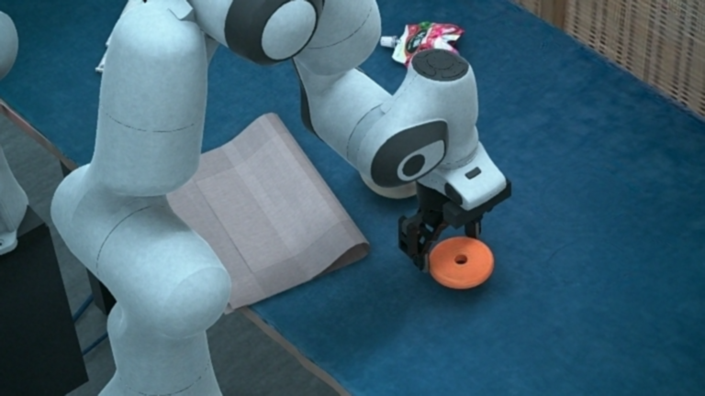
Q: What's the distance to the orange disc near (463,247) from the camera position? Use a full sentence.
A: The orange disc near (463,247) is at a depth of 2.33 metres.
Q: camera to the surface at (547,334) distance pls
Use a full sentence.
A: Looking through the camera, the surface at (547,334) is about 2.26 metres away.
Q: In this picture, how far from the camera is the surface at (560,103)? Use a full sentence.
A: In this image, the depth of the surface at (560,103) is roughly 2.57 metres.
Q: Next, the distance between the surface at (600,330) and the orange disc near (463,247). Use a full sentence.
A: Taking depth into account, the surface at (600,330) and the orange disc near (463,247) are 0.21 metres apart.
